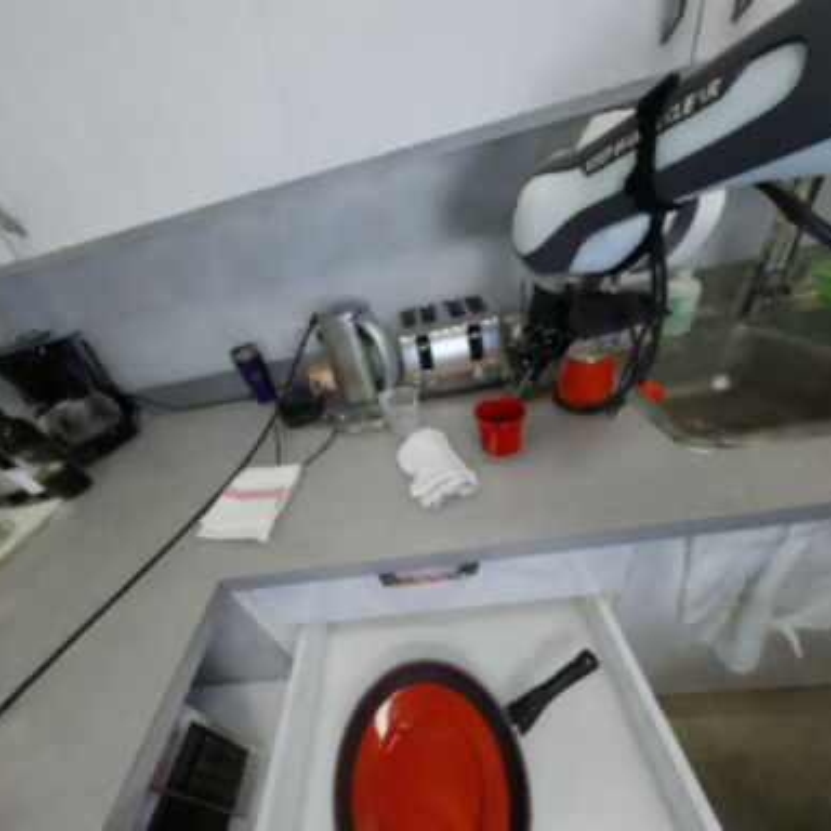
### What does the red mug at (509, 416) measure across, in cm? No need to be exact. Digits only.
8

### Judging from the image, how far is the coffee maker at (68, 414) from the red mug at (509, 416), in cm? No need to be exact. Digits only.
117

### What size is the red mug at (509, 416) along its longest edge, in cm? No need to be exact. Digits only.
11

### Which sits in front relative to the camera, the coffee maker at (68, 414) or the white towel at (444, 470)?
white towel

